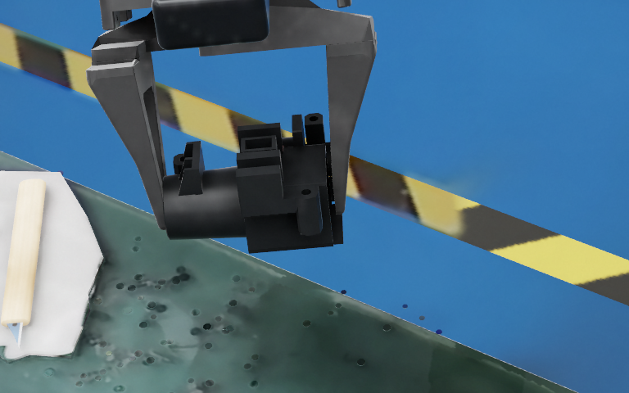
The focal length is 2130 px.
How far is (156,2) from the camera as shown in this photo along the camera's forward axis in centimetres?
78.3

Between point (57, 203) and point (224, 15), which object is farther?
point (57, 203)

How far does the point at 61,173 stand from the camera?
116.8cm

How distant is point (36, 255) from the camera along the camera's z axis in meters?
1.116

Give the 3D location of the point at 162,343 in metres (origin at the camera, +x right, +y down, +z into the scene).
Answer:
(-0.077, 0.074, 1.071)

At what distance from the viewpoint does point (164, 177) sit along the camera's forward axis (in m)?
0.903

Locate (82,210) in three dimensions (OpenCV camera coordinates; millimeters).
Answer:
(-125, 8, 1142)

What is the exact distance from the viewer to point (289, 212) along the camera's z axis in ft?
2.886

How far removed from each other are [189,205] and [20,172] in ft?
0.980

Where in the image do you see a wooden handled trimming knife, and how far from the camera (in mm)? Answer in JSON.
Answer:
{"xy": [28, 220], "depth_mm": 1132}

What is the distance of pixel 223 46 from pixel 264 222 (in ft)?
0.265

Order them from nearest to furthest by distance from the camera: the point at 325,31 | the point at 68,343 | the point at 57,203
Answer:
the point at 325,31
the point at 68,343
the point at 57,203

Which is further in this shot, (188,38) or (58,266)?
(58,266)

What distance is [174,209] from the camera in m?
0.893

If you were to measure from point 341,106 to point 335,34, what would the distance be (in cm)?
3.1

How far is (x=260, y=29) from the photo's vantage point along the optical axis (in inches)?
31.06

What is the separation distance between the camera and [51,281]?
1108mm

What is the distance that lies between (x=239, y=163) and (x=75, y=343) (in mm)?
231
